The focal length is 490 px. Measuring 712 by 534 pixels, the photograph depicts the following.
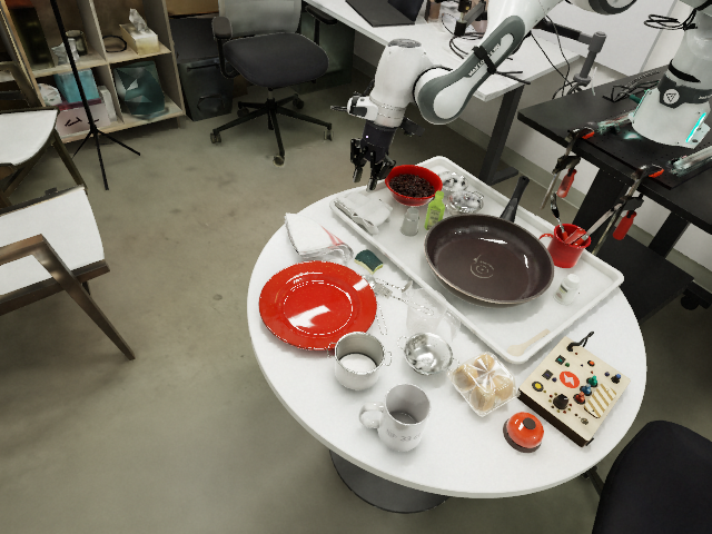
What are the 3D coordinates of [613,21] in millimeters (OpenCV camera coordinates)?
(1141, -1087, 2188)

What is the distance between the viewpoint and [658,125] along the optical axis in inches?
48.96

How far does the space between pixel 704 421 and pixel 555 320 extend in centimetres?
117.7

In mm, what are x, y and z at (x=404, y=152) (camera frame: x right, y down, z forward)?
(292, -689, 2983)

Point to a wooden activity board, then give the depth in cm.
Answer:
(567, 378), 98.7 cm

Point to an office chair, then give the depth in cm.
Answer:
(260, 58), 250.1 cm

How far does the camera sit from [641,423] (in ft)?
5.89

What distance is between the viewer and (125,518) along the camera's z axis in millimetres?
1427

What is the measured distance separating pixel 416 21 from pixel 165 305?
72.27 inches

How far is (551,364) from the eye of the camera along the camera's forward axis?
39.72 inches

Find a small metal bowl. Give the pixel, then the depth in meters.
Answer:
(419,354), 1.023 meters

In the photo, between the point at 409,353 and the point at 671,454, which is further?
the point at 671,454

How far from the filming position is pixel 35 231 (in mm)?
1683

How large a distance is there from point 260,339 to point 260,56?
1.95m

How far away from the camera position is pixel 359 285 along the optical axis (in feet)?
3.72

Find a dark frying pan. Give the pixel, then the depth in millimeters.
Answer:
(467, 269), 1215 millimeters

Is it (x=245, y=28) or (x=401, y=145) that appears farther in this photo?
(x=401, y=145)

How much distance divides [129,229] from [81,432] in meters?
1.01

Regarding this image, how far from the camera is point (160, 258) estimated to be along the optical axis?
2181 millimetres

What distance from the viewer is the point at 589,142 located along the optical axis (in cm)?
131.7

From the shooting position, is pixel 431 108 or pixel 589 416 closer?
pixel 589 416
